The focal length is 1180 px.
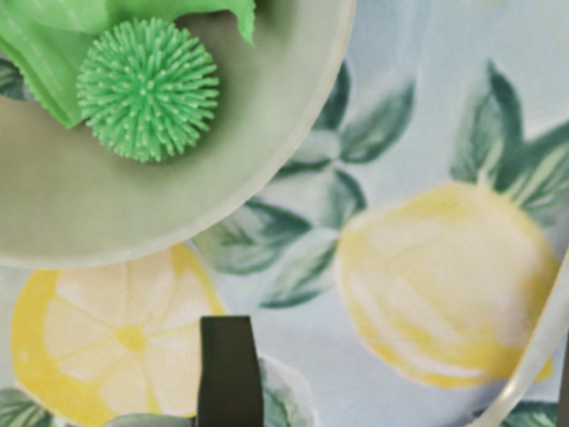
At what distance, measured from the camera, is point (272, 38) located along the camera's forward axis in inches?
12.45

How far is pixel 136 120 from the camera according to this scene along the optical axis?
307 mm

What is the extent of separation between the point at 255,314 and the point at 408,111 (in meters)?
0.080

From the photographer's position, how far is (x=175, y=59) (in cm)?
30.3

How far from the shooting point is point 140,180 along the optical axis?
1.053ft

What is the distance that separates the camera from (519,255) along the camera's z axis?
1.259ft

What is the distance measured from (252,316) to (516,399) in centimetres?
8.8

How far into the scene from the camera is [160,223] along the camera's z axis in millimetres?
303

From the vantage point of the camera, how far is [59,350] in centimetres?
37.9

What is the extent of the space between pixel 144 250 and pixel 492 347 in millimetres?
145

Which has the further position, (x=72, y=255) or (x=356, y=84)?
(x=356, y=84)

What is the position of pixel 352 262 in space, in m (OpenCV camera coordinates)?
(0.021, 0.015, 0.378)

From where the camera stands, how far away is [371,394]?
396mm

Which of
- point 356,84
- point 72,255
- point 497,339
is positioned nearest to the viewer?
point 72,255

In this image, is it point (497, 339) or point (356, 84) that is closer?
point (356, 84)

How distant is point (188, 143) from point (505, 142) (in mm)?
107

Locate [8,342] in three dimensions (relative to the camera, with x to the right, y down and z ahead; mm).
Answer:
(-89, 42, 375)

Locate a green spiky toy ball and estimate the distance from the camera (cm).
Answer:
(147, 78), 30.6 cm
